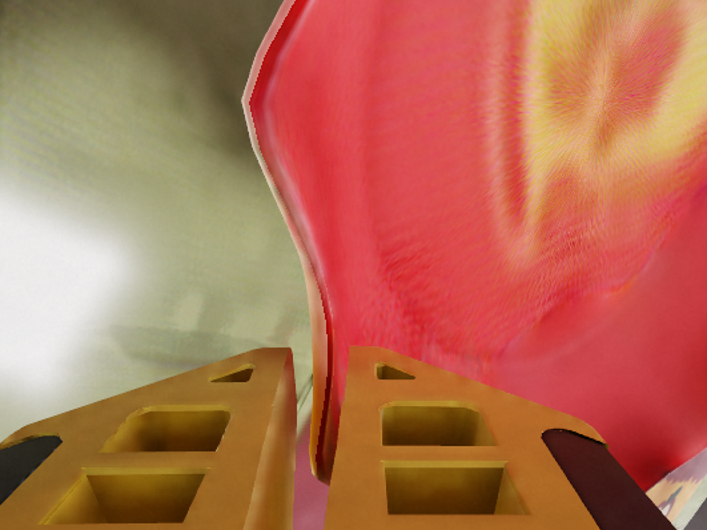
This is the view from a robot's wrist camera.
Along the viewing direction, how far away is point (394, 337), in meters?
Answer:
0.120 meters
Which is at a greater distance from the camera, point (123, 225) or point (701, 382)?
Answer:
Point (701, 382)
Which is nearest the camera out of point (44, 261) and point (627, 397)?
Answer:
Point (44, 261)
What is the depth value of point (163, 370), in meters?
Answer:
0.172 meters
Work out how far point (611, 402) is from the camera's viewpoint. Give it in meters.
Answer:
0.168 meters
